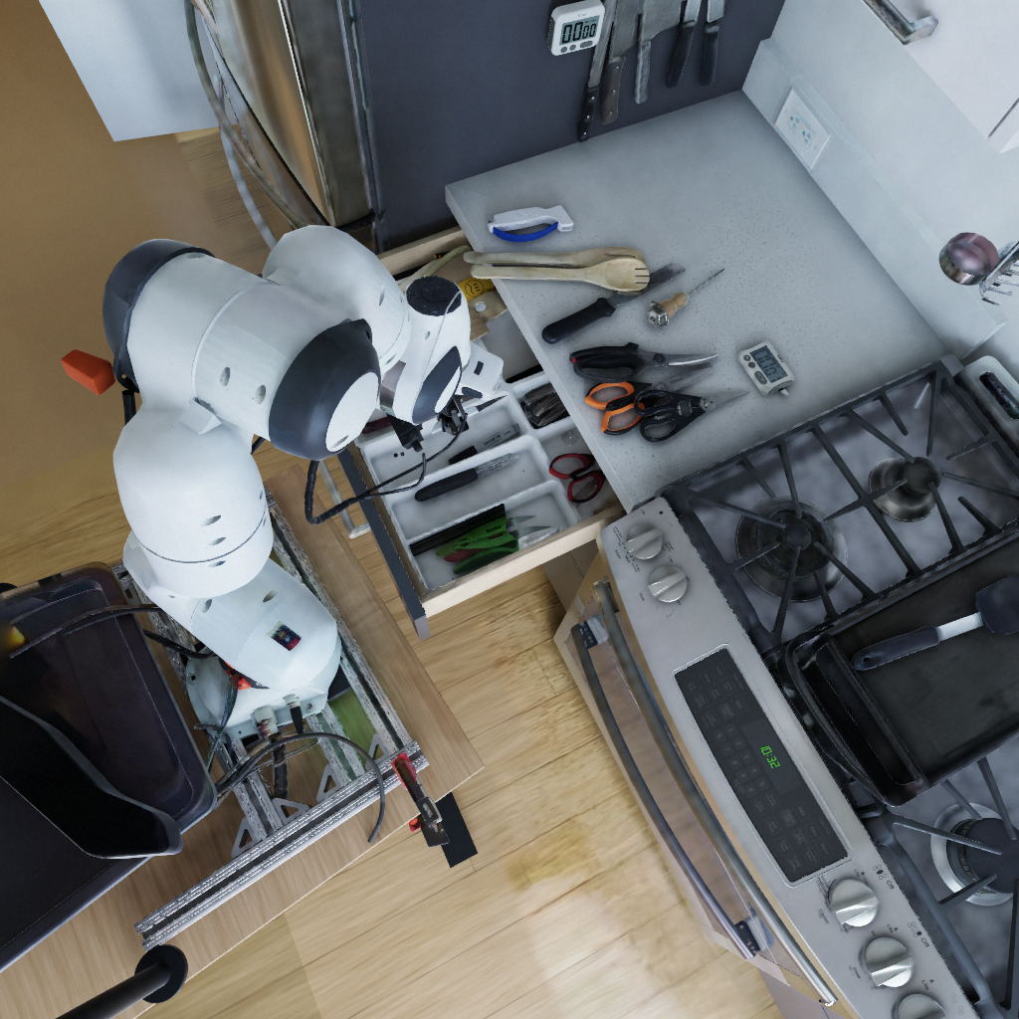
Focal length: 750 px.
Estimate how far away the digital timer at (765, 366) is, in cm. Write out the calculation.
Physical span ≈ 9.9 cm
Edges: (751, 346), (785, 395)
Span in the image = √((785 - 751)² + (395 - 346)²) = 60 px
Distance = focal length · physical span / span in the image = 750 · 9.9 / 60 = 123.8 cm
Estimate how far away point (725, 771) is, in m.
1.002
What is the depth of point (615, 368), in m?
1.207
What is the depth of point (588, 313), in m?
1.220
